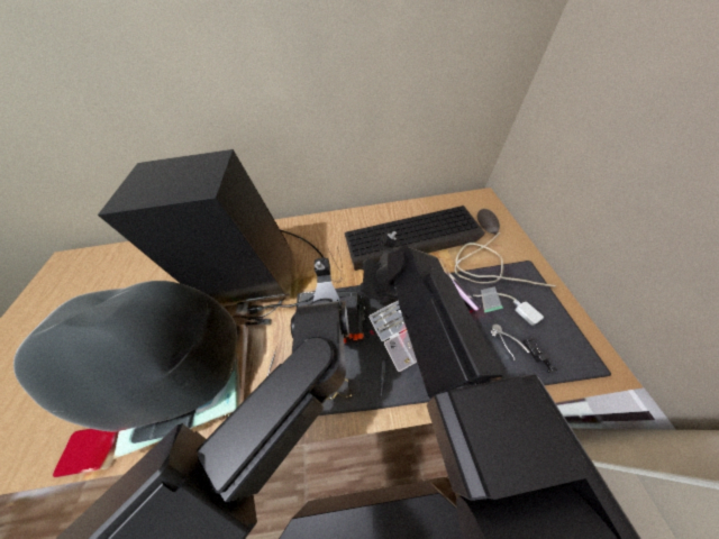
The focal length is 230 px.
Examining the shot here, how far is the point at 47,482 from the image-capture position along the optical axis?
397 mm

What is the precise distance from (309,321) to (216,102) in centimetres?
53.6

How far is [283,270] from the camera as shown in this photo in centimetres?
55.5

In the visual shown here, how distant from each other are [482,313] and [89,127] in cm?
96.3

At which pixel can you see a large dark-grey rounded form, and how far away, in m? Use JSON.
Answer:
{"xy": [161, 329], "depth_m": 0.322}

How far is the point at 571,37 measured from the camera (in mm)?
444

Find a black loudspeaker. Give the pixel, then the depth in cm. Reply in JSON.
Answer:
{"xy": [183, 225], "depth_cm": 35.7}

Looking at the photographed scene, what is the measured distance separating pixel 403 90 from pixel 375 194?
28.4 cm

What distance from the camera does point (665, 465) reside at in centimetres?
23.0

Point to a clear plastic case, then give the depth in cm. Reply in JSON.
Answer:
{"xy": [399, 339], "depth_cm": 48.8}

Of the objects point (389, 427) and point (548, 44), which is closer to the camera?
point (389, 427)

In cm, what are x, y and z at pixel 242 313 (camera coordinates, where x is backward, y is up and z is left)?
(-54.4, -10.6, 28.1)

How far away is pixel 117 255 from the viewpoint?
0.700 metres

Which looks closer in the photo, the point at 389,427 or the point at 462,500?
the point at 462,500

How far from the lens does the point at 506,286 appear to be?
0.542 meters

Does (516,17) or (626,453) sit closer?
(626,453)

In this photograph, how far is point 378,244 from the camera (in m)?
0.625

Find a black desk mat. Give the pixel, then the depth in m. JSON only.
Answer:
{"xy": [565, 356], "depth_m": 0.447}

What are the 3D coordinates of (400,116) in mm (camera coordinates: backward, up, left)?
(-566, 382, -102)

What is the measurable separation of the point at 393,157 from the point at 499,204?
1.181 feet

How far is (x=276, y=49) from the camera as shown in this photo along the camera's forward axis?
1.446ft
